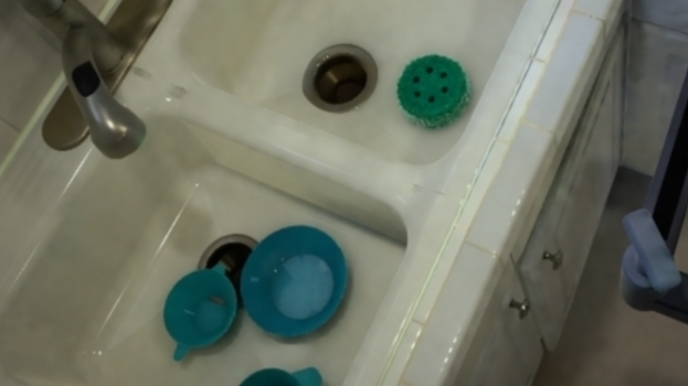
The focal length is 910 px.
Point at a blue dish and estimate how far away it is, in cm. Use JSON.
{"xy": [298, 287], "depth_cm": 121.6}
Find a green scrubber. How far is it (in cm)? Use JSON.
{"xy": [447, 94], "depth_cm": 125.8}
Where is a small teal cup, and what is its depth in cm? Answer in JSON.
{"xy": [193, 291], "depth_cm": 122.4}
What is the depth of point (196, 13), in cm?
122.3
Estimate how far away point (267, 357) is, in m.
1.184
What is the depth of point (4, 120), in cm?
113.1
